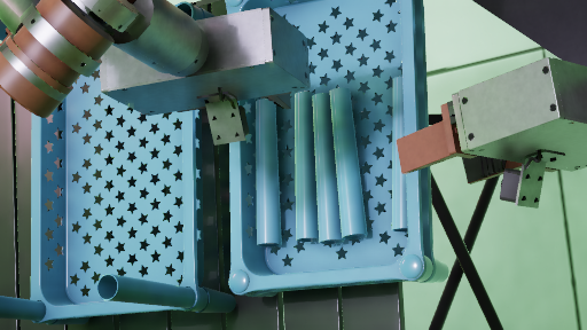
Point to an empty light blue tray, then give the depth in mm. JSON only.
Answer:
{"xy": [70, 205], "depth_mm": 1506}

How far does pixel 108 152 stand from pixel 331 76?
239 millimetres

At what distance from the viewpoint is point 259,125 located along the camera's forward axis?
1405mm

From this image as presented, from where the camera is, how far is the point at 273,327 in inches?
55.61

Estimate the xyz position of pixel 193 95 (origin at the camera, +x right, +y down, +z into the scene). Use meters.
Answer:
(-0.079, -0.055, 1.251)

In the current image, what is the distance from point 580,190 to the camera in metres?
1.798

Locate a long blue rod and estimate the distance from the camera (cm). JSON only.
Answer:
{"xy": [346, 123], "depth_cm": 136.3}

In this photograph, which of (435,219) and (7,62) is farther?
(435,219)

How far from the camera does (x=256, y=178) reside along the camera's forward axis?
55.35 inches

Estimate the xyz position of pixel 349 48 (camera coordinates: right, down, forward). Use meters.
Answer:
(0.050, -0.104, 1.412)

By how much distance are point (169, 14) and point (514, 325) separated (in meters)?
0.820

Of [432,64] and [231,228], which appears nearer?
[231,228]

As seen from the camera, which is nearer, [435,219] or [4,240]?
[4,240]

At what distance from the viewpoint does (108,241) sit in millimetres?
1477

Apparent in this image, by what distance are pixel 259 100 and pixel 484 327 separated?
550mm

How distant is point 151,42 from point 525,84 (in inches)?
10.39

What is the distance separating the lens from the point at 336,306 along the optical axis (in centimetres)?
138.3

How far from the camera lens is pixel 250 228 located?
1396mm

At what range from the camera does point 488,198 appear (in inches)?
67.16
